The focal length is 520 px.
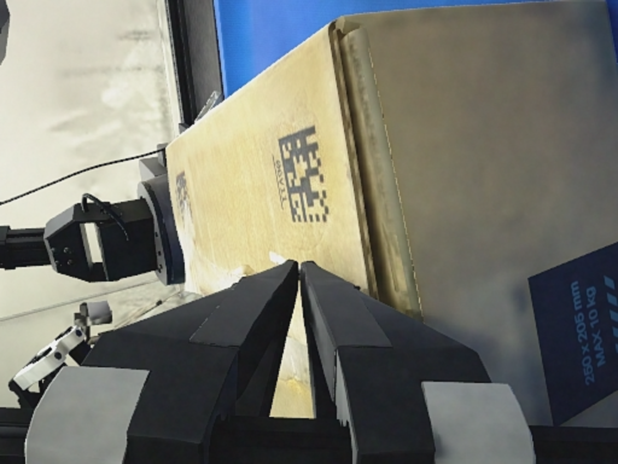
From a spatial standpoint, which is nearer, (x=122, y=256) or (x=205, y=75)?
(x=122, y=256)

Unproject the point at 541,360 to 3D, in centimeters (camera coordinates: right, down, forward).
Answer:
(7.4, 4.1, 16.4)

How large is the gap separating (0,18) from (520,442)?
16.29 inches

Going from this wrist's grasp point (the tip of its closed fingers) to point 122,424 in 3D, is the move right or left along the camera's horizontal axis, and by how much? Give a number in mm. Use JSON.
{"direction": "left", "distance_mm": 24}

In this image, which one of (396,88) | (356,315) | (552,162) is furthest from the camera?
(552,162)

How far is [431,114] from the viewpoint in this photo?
14.6cm

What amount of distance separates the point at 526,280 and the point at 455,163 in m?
0.045

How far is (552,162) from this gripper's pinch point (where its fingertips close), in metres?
0.089

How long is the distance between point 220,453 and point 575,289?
137mm

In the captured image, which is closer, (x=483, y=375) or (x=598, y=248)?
(x=483, y=375)

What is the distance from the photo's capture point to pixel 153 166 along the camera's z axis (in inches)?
27.53

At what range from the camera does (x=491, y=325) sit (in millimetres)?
155

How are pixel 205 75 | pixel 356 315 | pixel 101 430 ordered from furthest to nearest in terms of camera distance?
pixel 205 75 → pixel 356 315 → pixel 101 430

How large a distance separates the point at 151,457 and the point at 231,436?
17 millimetres

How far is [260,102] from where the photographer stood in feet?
0.628

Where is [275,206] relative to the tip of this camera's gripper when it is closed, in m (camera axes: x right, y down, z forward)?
(-0.010, -0.020, 0.036)

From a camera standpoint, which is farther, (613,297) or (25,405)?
(25,405)

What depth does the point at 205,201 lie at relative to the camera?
0.284 m

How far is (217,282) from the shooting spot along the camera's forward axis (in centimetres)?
29.4

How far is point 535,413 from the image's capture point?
16.2 cm

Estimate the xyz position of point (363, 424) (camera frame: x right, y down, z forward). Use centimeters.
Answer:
(0.8, 2.8, 7.5)

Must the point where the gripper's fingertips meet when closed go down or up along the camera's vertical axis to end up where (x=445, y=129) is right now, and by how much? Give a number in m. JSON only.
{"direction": "up", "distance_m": 0.040}

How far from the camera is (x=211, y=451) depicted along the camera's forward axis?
0.082m

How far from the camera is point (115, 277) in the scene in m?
0.591

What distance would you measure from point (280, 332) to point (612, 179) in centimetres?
13.1

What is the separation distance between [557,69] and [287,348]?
0.160m

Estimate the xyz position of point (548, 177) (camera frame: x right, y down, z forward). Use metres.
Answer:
(0.078, -0.018, 0.168)
